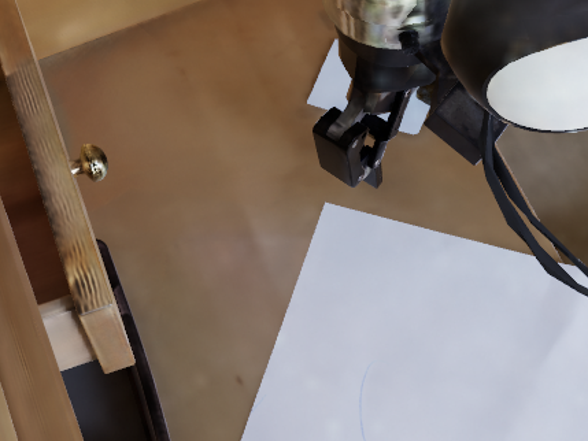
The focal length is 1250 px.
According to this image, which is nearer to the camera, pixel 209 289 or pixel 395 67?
pixel 395 67

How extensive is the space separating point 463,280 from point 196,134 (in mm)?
221

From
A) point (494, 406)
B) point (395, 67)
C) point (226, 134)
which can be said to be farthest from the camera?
point (226, 134)

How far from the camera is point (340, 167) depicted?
0.78m

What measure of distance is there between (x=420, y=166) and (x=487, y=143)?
25.2 cm

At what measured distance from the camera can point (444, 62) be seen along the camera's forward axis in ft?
2.23

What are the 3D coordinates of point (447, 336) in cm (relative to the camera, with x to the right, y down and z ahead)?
(10.1, 7.6, 83.0)

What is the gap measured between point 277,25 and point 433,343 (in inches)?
11.01

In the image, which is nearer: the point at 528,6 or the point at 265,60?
the point at 528,6

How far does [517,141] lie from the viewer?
107.4 centimetres

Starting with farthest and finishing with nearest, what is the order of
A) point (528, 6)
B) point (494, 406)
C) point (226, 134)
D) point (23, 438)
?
point (226, 134) → point (494, 406) → point (528, 6) → point (23, 438)

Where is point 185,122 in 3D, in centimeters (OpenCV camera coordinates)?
(-7.9, -7.2, 91.6)

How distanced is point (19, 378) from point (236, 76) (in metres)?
0.52

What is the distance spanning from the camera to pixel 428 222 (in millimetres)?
869

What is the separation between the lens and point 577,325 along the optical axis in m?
0.83

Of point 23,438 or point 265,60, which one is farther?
point 265,60

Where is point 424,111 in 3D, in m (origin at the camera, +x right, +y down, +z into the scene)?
(0.094, -0.079, 0.905)

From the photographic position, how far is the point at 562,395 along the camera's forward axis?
2.646 ft

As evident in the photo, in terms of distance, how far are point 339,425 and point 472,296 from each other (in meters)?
0.13

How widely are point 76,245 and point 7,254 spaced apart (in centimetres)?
14.1

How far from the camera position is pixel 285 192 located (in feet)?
2.91

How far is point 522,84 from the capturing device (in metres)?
0.54

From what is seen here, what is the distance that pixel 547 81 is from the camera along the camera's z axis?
1.751 ft
